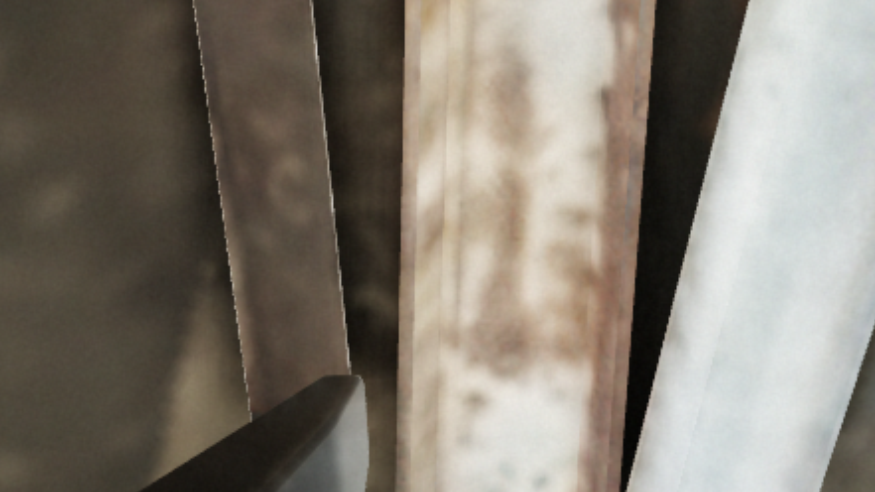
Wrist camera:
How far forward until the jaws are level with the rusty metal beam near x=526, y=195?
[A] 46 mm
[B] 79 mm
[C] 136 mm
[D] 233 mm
B
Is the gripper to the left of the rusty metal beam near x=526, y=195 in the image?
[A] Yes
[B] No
B
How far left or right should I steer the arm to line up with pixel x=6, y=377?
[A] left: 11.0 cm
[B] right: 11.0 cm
A
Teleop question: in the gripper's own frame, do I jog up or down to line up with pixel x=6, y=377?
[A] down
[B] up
A
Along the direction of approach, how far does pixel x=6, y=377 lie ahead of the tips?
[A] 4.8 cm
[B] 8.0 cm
B
